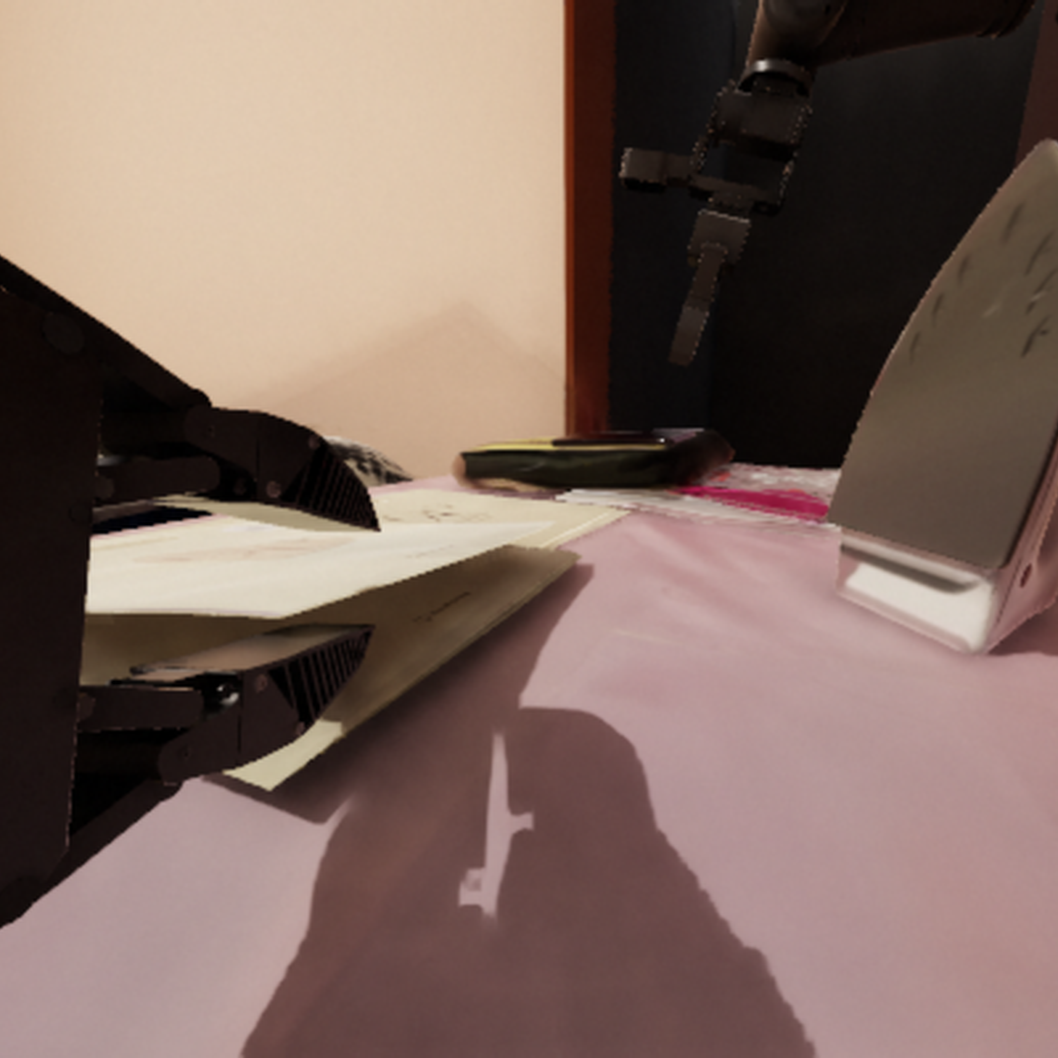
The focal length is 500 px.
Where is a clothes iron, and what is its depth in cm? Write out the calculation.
Pixel: (919, 535)
Opposite edges: (960, 650), (989, 201)
Size in the image = √((989 − 960)² + (650 − 201)²) = 450 px
Actual size ≈ 24.1 cm
Distance from the camera = focal length × actual size ÷ size in the image = 500 × 24.1 ÷ 450 = 26.8 cm
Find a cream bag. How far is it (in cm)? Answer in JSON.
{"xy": [152, 588], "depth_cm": 20.4}
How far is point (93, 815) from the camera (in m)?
0.086
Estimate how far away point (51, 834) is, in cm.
6.5
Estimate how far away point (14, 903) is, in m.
0.061
